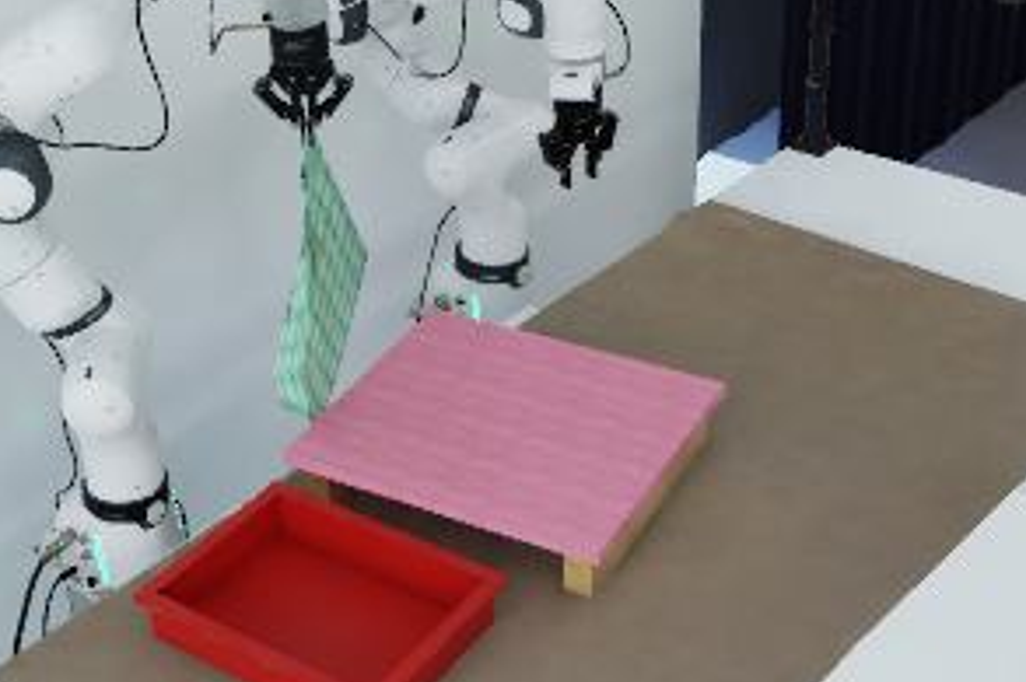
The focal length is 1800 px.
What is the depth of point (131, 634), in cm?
233.7
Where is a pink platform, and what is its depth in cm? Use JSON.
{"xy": [527, 459], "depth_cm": 245.3}
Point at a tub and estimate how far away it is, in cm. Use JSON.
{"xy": [274, 585], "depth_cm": 239.6}
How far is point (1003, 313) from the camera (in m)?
2.864
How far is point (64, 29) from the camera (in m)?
2.212
